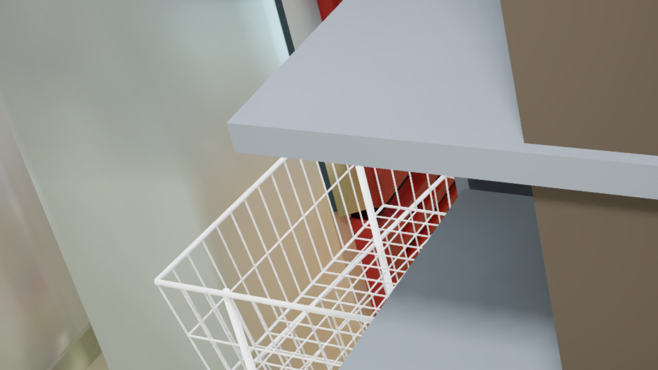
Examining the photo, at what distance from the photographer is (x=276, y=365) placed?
159.9 centimetres

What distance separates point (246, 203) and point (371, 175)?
0.405 m

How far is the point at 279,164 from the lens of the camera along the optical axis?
1.640m

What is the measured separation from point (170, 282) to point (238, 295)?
0.090 m

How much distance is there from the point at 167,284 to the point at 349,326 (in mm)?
334

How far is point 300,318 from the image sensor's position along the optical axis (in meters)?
1.667

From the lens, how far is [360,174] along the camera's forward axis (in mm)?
1691

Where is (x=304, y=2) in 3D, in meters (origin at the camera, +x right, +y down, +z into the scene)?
(-0.033, -0.244, 1.824)

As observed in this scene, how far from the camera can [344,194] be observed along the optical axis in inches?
78.48

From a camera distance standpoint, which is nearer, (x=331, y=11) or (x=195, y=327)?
(x=195, y=327)

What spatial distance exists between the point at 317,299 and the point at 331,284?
0.029 meters

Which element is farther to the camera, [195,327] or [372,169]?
[372,169]

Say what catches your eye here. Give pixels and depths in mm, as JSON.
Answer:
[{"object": "white wire basket", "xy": [223, 293], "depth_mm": 1448}]

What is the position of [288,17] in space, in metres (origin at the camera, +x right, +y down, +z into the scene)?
(-0.055, -0.225, 1.832)

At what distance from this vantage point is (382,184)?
199.3 centimetres

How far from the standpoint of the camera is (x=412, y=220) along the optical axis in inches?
71.42

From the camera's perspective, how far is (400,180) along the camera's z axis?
6.689ft
